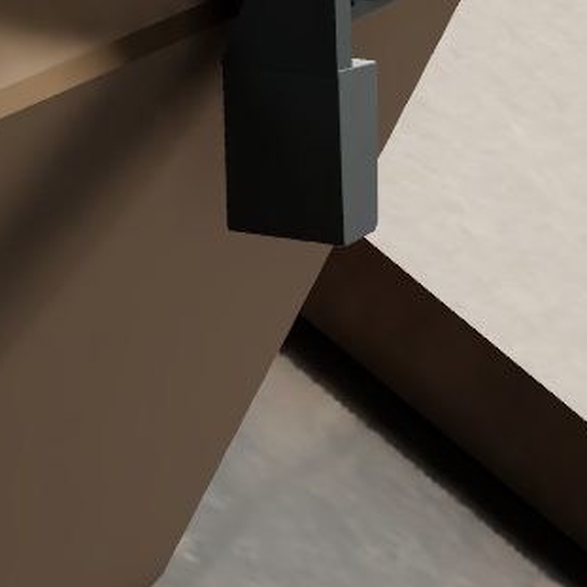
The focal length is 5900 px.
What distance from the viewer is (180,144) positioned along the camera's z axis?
65.2 centimetres

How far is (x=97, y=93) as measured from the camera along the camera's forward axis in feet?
2.045

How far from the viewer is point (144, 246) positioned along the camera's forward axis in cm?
66.4

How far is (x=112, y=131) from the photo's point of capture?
2.078ft

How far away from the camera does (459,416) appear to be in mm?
799

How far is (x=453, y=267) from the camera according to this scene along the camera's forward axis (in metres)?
0.803

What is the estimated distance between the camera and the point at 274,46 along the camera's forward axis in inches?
24.88

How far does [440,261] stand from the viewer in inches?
31.60

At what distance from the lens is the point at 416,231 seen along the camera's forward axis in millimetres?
806

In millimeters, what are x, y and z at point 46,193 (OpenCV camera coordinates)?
(-26, -11, 630)
